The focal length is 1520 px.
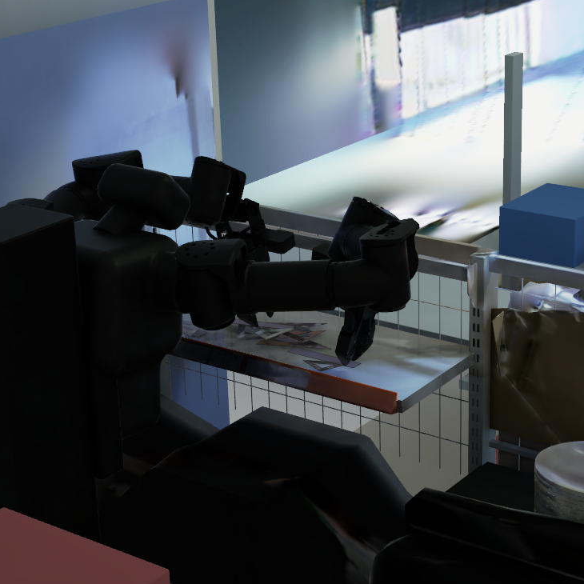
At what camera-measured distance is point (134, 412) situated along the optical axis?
268.7cm

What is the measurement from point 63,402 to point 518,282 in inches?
92.39

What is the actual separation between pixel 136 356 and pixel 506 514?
74.9cm

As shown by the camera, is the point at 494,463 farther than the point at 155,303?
Yes

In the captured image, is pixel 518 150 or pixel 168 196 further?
pixel 518 150

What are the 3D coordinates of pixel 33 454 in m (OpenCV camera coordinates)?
(-0.430, 0.269, 2.519)

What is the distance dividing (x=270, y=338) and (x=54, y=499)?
0.707 metres

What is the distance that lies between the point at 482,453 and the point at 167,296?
0.879 metres

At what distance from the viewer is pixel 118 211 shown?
8.787 ft

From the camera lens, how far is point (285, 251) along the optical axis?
299.2cm

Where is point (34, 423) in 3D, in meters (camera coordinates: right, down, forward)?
(-0.426, 0.218, 2.509)

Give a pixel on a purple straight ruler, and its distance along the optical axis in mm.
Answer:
(333, 360), 2994 mm

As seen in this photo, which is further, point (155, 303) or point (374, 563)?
point (374, 563)

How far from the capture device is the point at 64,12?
3.350m

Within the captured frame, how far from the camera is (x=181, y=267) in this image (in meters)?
2.529

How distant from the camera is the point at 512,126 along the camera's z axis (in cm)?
442.3

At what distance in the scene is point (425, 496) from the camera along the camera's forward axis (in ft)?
9.416

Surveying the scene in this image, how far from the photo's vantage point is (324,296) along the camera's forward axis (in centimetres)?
247.6
